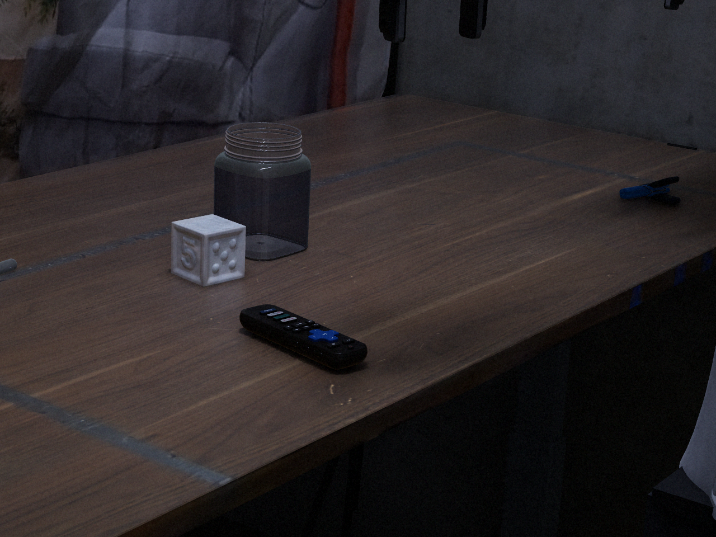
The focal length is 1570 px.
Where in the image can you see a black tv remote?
(276, 319)

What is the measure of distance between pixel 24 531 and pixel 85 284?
51.9 cm

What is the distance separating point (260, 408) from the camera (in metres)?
1.26

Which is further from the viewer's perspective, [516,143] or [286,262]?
[516,143]

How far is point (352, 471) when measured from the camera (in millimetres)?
2734

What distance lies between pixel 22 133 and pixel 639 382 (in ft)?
3.33

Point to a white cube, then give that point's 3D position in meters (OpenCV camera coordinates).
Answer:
(220,239), at (-0.135, -0.028, 1.540)

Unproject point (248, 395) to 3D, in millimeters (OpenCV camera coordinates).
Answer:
(-90, 104, 1282)

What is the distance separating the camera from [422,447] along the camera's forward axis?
8.676ft

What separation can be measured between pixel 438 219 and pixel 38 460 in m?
0.77

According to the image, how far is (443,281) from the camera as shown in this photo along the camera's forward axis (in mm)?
1595

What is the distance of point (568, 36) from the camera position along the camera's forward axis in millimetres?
2326

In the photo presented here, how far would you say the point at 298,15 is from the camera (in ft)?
7.44

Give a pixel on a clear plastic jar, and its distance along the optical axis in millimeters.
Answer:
[278, 178], 1606 millimeters

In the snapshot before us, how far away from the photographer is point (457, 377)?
4.457 ft

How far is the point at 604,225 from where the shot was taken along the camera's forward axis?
182.5 cm

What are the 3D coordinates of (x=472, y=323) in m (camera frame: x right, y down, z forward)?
(0.108, 0.051, 1.477)

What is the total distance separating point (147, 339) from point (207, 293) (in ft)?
0.46

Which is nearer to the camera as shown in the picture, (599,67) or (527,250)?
(527,250)

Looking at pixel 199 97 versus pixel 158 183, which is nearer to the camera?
pixel 158 183
